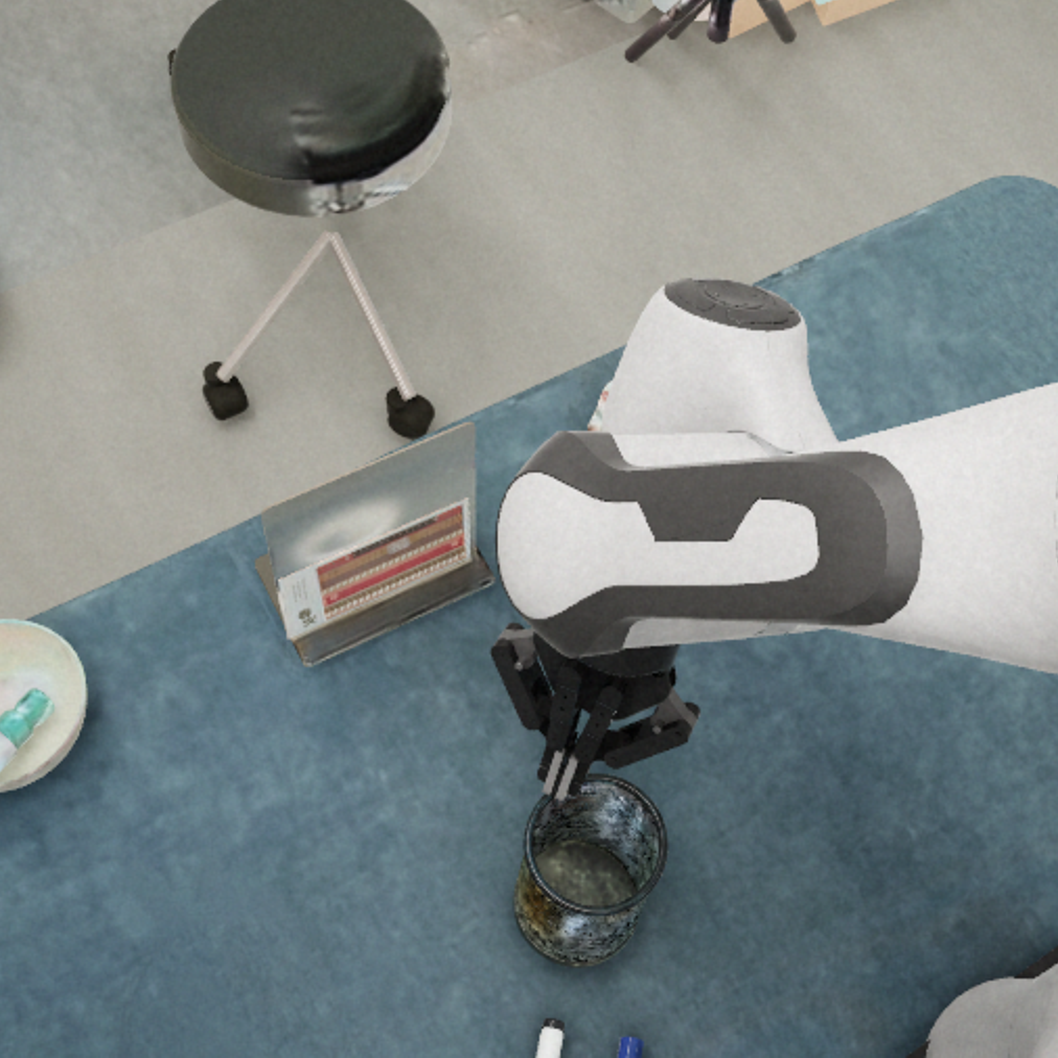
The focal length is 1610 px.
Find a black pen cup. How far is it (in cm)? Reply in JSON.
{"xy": [590, 900], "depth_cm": 104.8}
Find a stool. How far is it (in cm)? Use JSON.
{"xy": [308, 84], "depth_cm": 173.1}
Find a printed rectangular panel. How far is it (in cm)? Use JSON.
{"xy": [310, 592], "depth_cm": 109.1}
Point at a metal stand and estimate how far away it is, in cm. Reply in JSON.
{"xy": [339, 513], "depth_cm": 102.7}
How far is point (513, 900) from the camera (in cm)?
104.0
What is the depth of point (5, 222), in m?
2.17
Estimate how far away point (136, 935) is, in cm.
101.9
